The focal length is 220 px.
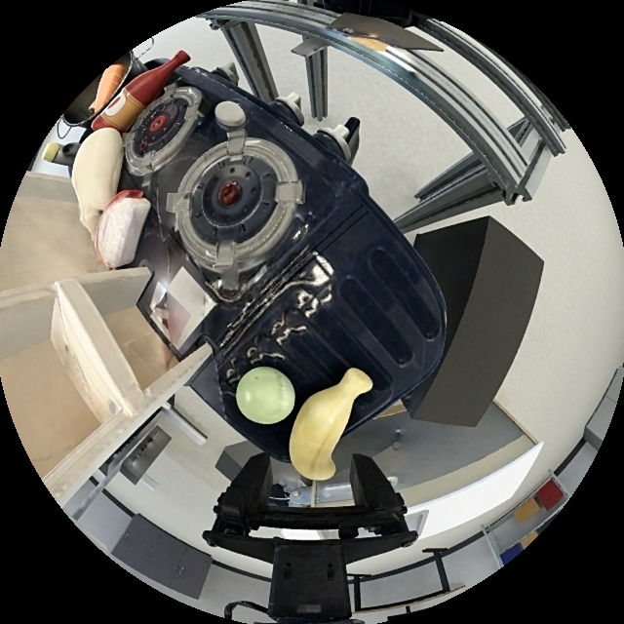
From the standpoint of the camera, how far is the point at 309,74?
32.0 centimetres

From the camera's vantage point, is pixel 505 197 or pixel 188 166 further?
pixel 505 197

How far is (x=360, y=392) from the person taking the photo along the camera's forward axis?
0.109m

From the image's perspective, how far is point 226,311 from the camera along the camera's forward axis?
13.0 centimetres

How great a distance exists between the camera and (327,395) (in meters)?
0.117

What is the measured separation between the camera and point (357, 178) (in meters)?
0.110

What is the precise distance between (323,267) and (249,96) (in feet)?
0.460

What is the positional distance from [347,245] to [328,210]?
0.023 m

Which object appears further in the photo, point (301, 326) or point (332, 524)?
point (301, 326)

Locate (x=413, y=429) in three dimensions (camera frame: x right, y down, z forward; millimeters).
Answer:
(328, 378, 585)

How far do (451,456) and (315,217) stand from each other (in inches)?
26.17

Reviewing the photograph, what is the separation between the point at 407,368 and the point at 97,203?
0.254m

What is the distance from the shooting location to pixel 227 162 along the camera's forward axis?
10.6cm

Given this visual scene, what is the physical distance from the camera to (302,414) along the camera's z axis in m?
0.118

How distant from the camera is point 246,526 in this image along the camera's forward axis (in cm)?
6.7

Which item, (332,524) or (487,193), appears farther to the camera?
(487,193)

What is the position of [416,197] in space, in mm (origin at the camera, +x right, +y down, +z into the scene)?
(326, -356, 565)
